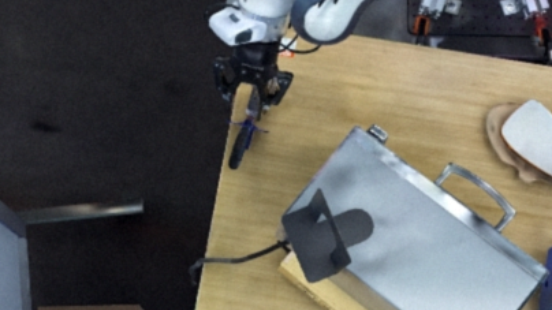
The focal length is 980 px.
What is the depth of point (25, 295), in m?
2.578
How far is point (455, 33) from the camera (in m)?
2.092
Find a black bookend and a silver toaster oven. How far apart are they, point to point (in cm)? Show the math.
Black bookend: pixel (324, 258), depth ≈ 155.1 cm
Silver toaster oven: pixel (401, 280), depth ≈ 154.6 cm
Offset across the image ≈ 12.4 cm
Depth offset = 155.1 - 154.6 = 0.5 cm
Distance = sqrt(offset across the image^2 + depth offset^2) = sqrt(12.4^2 + 0.5^2) = 12.4 cm
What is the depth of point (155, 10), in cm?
290.6
